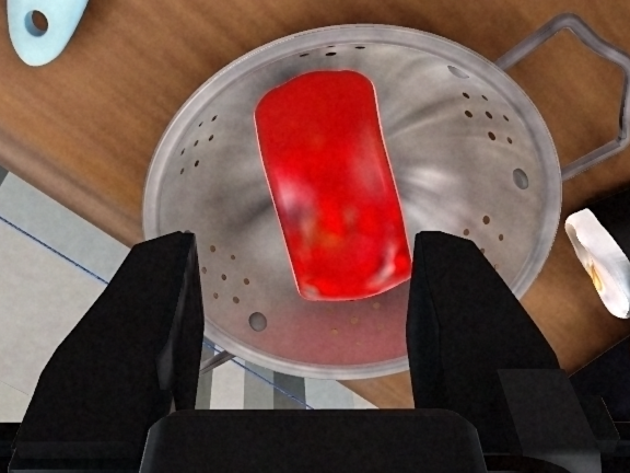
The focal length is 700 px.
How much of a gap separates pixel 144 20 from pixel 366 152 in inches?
2.58

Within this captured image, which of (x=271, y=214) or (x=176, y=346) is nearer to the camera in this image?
(x=176, y=346)

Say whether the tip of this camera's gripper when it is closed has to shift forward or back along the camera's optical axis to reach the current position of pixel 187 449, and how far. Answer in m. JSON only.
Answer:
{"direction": "back", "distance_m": 0.076}

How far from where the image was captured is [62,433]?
8.2 cm

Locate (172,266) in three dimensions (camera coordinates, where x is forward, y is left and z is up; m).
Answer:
(0.112, 0.023, -0.005)

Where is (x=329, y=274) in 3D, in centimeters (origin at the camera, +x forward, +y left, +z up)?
(16.3, -0.3, -0.9)

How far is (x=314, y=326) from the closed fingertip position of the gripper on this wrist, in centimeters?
6.5

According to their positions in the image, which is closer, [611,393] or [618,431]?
[618,431]

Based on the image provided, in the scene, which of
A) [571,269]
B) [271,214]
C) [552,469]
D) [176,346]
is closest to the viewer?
[552,469]

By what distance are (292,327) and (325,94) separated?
0.229 feet

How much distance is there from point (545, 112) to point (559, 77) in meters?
0.010

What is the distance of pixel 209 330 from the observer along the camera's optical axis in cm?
17.7

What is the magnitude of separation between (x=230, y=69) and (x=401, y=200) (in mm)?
71

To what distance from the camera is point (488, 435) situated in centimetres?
8.8

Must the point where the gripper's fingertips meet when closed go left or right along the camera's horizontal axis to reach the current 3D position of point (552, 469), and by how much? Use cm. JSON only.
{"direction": "right", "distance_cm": 2.7}

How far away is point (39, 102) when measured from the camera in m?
0.180

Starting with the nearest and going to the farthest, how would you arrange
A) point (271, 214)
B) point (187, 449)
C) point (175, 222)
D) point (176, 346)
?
point (187, 449), point (176, 346), point (175, 222), point (271, 214)

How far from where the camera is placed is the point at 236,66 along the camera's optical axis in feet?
0.455

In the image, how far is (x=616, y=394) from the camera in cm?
22.8

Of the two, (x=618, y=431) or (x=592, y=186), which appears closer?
(x=618, y=431)

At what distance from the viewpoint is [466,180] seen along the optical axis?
0.600 feet

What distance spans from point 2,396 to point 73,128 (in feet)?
0.461

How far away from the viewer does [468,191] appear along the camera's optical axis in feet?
0.603

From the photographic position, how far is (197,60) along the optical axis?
17.6cm

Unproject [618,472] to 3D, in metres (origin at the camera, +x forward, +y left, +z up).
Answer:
(0.090, -0.039, -0.030)

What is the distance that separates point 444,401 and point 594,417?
2.0cm

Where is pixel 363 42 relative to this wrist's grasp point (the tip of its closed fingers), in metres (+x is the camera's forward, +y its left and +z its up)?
(0.007, -0.011, 0.047)
